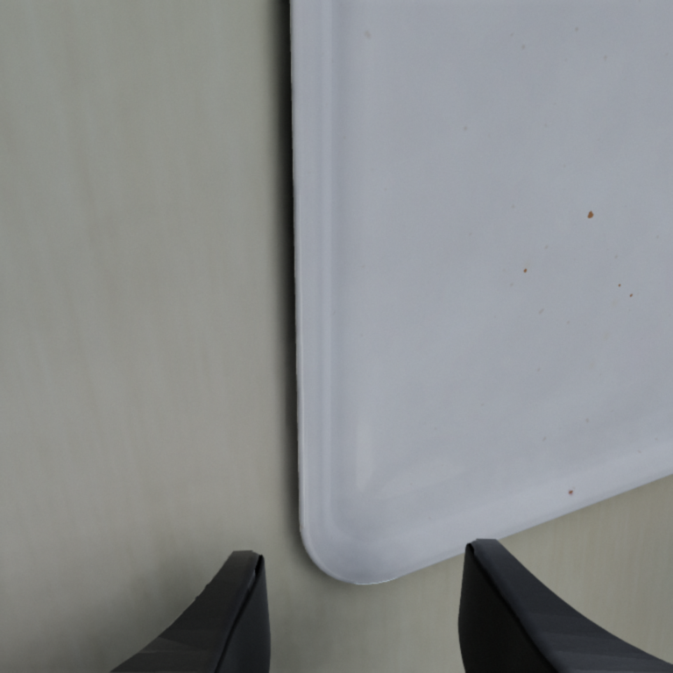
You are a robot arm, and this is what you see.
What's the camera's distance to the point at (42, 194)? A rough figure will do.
16 cm
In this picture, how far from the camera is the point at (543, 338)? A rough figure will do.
24 cm
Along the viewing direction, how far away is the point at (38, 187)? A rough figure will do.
16 cm
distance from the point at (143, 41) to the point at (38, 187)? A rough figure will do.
4 cm
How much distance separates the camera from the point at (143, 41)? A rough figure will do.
16 cm
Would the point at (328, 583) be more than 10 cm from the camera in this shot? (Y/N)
Y
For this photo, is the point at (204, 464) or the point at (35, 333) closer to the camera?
The point at (35, 333)
